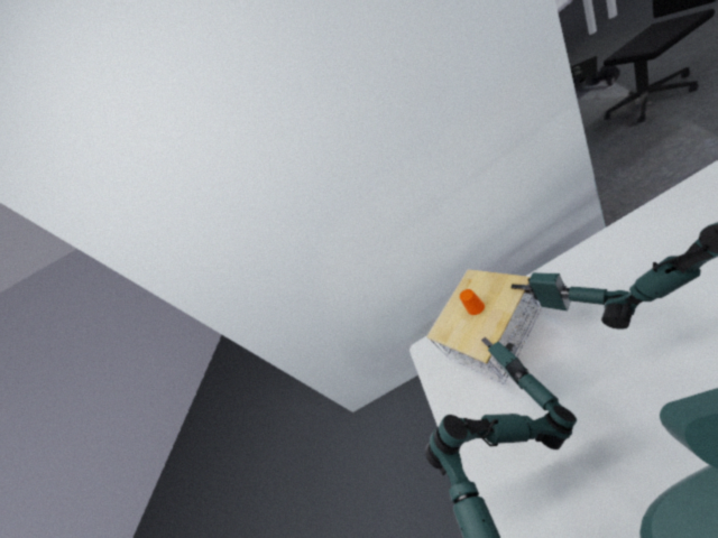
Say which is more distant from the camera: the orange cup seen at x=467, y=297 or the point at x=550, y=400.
orange cup seen at x=467, y=297
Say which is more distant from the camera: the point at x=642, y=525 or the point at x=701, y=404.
point at x=642, y=525
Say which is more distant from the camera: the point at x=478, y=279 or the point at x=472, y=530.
point at x=478, y=279
